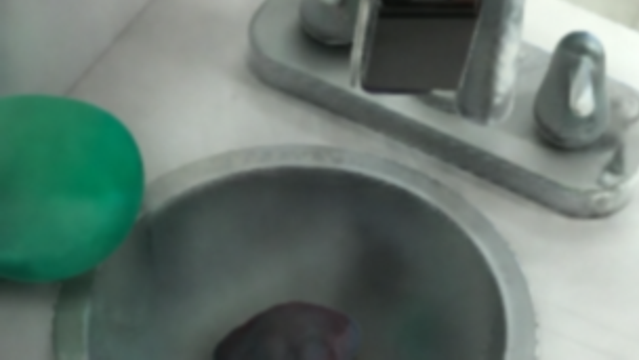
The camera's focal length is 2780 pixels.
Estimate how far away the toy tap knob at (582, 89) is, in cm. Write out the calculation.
Actual span ~ 2.5 cm
Edges: (538, 89), (607, 89)
Span in the image = 607 - 538 = 69 px
Depth = focal length * actual span / span in the image = 2780 * 2.5 / 69 = 100.7 cm
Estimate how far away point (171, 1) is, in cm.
104.7
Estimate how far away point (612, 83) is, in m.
1.02
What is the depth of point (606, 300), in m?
0.97
